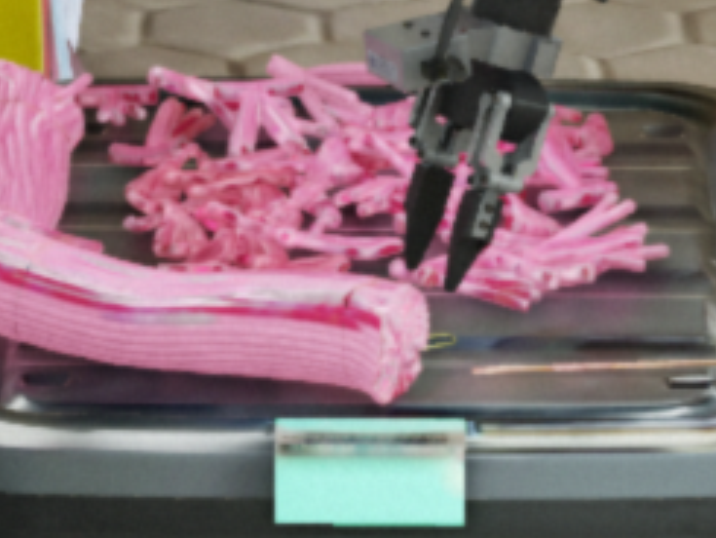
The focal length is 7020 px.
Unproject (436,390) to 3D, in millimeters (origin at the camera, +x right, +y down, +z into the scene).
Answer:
(44, 68, 3929)

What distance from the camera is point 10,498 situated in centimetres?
386.9

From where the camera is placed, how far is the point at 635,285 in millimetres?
4117

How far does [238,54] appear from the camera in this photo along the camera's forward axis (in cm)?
588.4

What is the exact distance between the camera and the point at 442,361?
3987 millimetres

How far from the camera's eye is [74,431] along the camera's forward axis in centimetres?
385.5

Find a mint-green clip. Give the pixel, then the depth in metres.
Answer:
(431,475), 3.843 metres

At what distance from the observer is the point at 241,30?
19.519 ft

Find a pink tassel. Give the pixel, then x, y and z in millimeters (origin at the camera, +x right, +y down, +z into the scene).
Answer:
[170,130], at (-116, -86, 4359)

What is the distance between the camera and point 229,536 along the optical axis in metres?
3.88

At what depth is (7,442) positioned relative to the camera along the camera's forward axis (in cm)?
385.7

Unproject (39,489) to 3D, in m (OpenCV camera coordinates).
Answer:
(-0.175, 0.121, 3.858)
